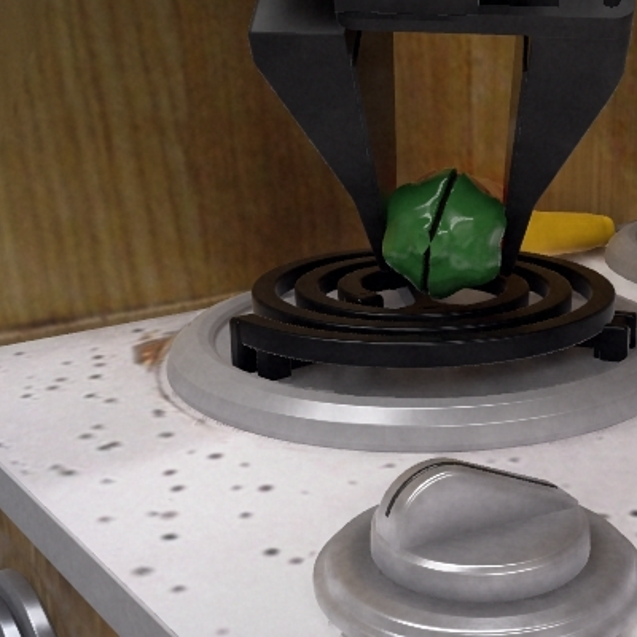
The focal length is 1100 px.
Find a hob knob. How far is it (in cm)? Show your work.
Position in the image: (421, 532)
Edge pixels: (376, 512), (587, 561)
Apparent size = √((587 − 376)² + (561 − 512)²) = 217 px
Physical size ≈ 3.5 cm
Depth = focal length × physical size ÷ apparent size = 1100 × 3.5 ÷ 217 = 17.7 cm
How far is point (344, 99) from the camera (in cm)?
23.9
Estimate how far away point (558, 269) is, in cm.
32.4
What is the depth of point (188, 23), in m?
0.33
